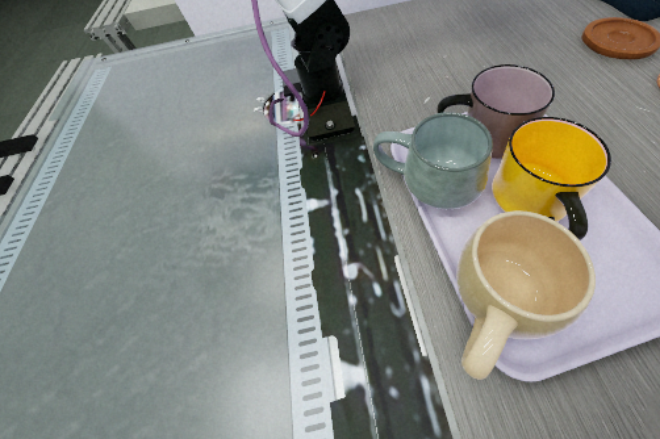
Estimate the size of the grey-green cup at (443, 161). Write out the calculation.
Physical span ≈ 9.8 cm
Edge pixels: (403, 176), (492, 145)
Span in the image = √((492 - 403)² + (176 - 145)²) = 94 px
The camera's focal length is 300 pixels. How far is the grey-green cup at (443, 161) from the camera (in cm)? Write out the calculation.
Depth = focal length × physical span / span in the image = 300 × 9.8 / 94 = 31.3 cm
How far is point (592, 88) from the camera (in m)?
0.450
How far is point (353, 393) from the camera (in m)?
0.265
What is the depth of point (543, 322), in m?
0.208
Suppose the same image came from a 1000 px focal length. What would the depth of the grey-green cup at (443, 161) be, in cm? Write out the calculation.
Depth = focal length × physical span / span in the image = 1000 × 9.8 / 94 = 104.3 cm
